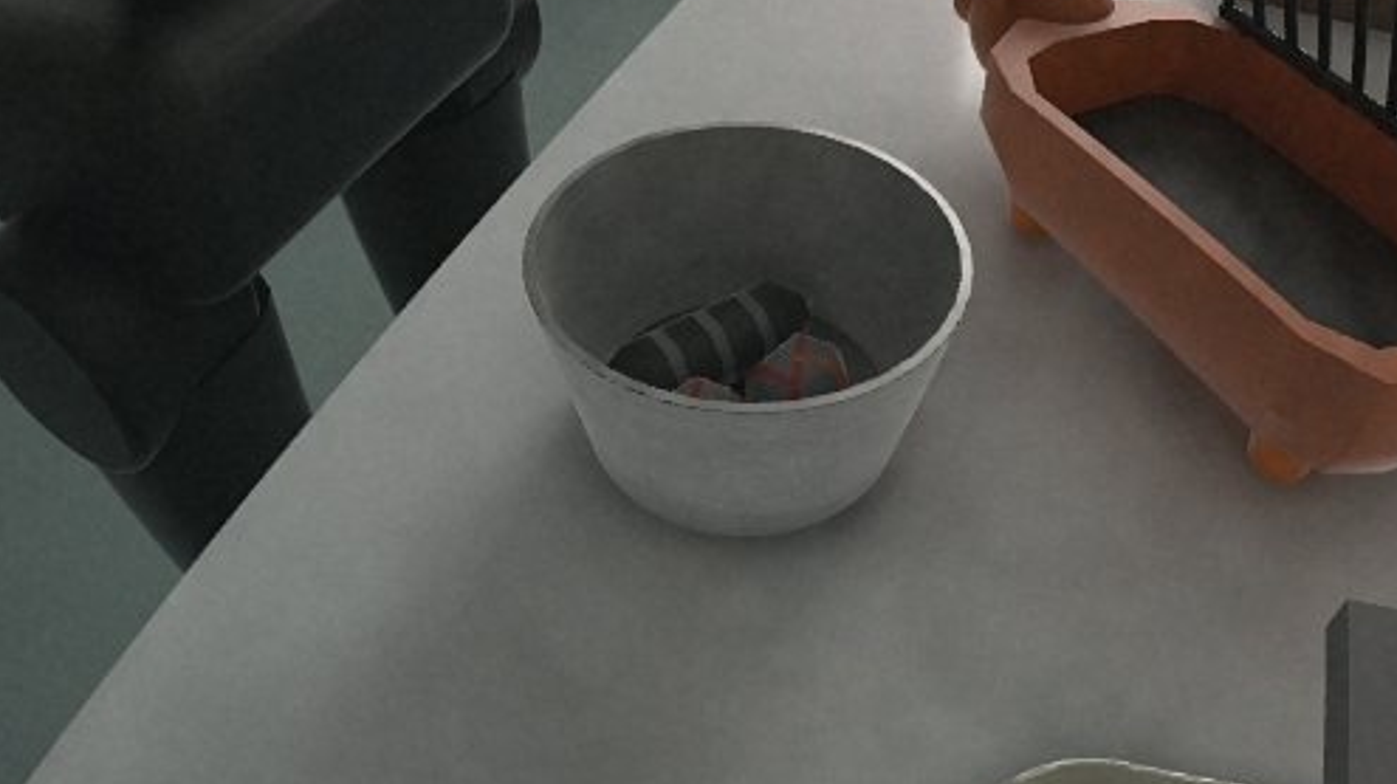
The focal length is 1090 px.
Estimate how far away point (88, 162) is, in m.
0.37
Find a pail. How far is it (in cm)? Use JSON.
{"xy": [622, 224], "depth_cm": 31.0}
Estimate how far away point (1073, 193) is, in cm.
31.5
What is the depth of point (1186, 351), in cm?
29.5
